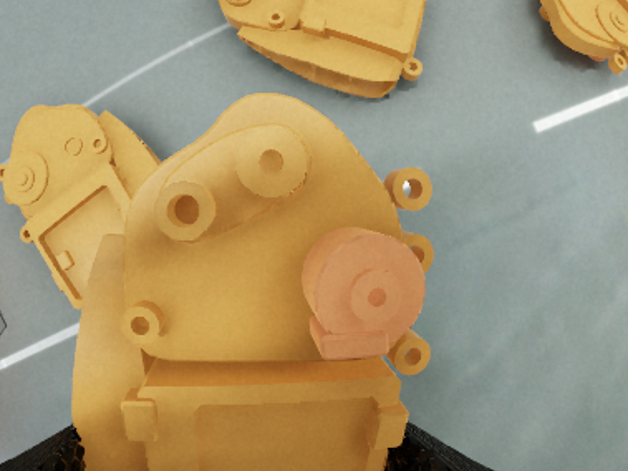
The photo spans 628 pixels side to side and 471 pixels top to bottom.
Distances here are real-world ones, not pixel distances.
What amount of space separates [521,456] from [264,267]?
191mm

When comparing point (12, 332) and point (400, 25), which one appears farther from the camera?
point (12, 332)

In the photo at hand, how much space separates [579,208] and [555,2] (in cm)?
9.9

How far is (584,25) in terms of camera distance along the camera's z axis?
0.146 m

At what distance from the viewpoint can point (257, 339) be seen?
7.3 centimetres

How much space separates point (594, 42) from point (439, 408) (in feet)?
0.622

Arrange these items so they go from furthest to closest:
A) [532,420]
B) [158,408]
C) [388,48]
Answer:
1. [532,420]
2. [388,48]
3. [158,408]

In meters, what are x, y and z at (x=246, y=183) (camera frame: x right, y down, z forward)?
(-0.011, -0.009, 0.065)

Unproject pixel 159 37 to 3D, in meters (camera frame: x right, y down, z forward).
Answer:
(-0.072, -0.102, 0.177)

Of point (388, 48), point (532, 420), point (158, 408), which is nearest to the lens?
point (158, 408)

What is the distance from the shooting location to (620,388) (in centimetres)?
17.3

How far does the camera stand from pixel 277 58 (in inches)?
6.57

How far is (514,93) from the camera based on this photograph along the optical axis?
0.176 m

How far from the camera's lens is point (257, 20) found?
0.517 feet

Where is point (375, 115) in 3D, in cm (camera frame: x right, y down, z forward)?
(2.9, -5.4, 17.6)

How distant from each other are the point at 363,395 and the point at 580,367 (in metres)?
0.173

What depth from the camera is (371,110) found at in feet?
0.577

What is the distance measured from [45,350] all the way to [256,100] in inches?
7.45

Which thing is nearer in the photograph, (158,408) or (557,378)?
(158,408)

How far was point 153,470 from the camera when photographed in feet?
0.209

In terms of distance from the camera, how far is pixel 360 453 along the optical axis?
72 mm

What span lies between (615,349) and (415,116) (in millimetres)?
162
